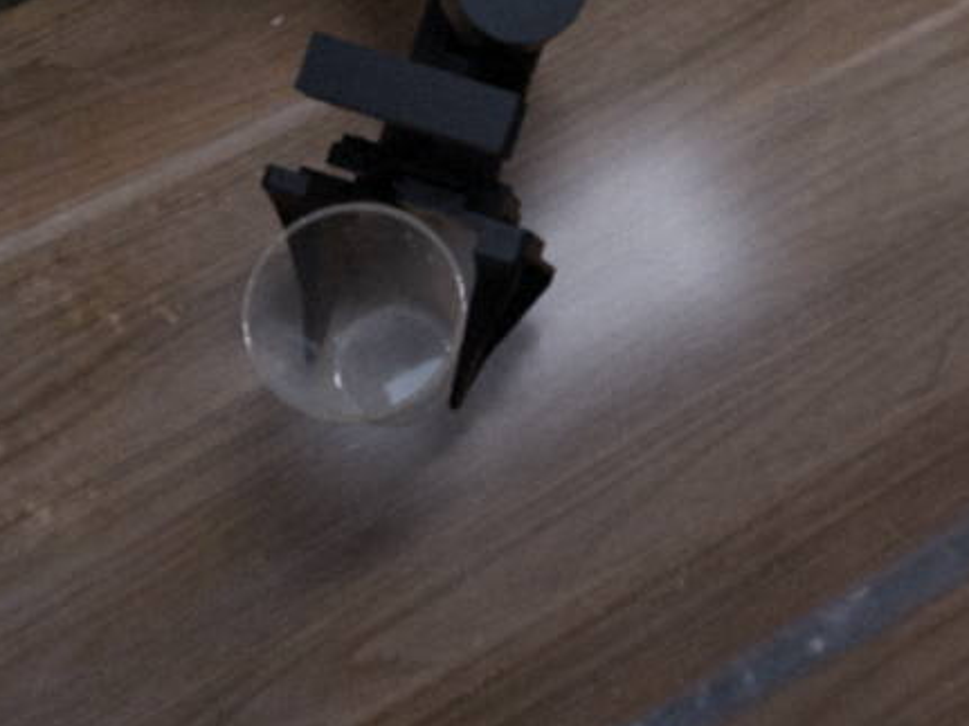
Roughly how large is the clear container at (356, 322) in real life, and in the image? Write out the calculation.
Physical span ≈ 9.5 cm
Edges: (329, 424), (377, 204)
Span in pixels = √((377 − 329)² + (424 − 204)²) = 225 px
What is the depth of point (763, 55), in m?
1.125
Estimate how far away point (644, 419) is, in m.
1.061
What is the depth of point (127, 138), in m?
1.060
